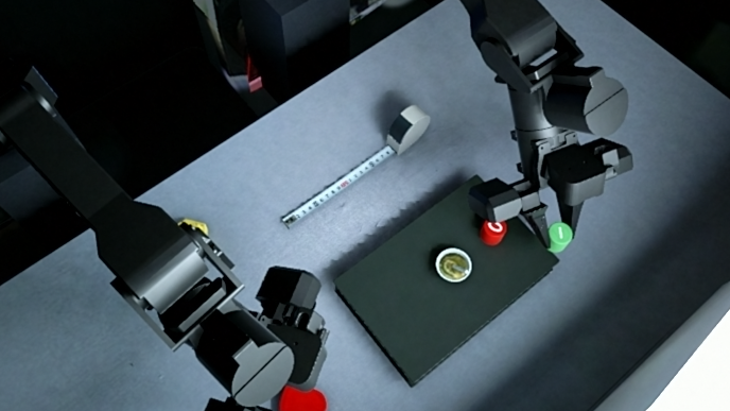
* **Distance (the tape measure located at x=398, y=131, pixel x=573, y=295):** 12.6 in.
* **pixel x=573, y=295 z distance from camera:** 34.5 in.
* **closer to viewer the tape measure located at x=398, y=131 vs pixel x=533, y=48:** Pixel x=533, y=48.
